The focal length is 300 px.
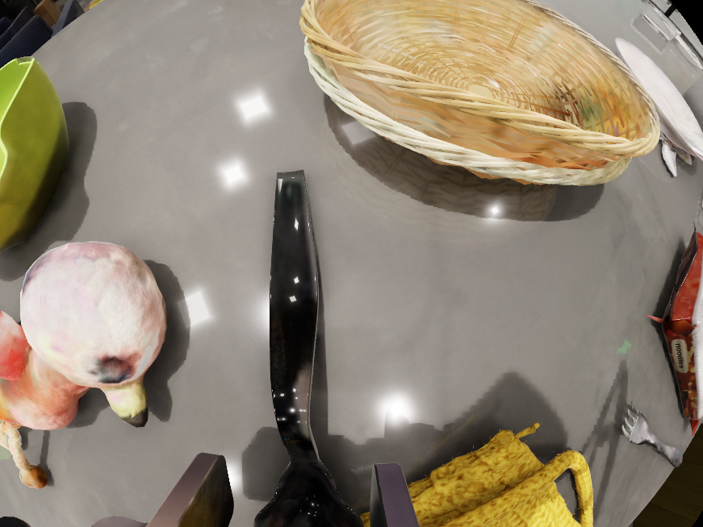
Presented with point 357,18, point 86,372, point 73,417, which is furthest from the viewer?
point 357,18

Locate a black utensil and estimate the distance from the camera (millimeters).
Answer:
(310, 507), 122 millimeters

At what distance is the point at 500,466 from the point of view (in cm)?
11.1

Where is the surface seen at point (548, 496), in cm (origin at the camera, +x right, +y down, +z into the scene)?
(12.3, 13.8, 11.5)

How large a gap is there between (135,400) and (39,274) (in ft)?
0.25

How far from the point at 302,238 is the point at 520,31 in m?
0.26

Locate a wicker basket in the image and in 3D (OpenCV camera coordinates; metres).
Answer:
(374, 122), at (0.011, -0.060, 0.119)

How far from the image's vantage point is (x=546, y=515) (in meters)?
0.11

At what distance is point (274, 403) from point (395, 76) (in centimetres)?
13.6

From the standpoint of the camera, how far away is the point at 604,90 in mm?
145

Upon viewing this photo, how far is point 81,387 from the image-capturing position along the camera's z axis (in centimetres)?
9.9

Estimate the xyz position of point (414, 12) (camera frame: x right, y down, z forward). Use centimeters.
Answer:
(5.1, -19.1, 16.9)

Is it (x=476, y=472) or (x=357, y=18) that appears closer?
(x=476, y=472)

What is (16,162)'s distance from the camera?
9.6cm

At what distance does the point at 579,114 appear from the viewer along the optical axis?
0.17m

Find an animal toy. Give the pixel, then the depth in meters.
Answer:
[77,327], 0.081 meters

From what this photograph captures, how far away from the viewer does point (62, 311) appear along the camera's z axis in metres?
0.08

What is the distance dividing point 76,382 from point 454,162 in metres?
0.20

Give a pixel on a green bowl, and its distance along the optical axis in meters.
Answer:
(21, 142), 0.097 meters

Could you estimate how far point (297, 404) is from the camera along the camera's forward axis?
107 millimetres

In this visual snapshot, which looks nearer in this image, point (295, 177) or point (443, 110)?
point (443, 110)
